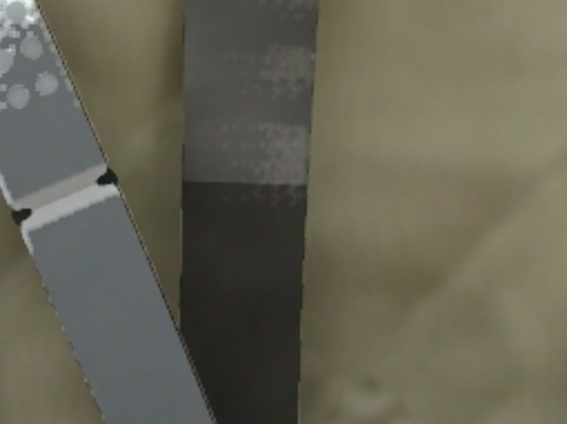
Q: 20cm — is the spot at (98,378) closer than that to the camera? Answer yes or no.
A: Yes.
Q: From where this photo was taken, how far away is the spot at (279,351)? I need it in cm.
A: 13.0cm.
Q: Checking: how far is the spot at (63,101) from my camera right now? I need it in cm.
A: 12.2cm.
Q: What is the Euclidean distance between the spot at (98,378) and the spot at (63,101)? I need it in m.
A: 0.027m.
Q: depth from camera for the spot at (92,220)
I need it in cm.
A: 12.4cm.
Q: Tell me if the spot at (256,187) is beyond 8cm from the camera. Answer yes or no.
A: Yes.
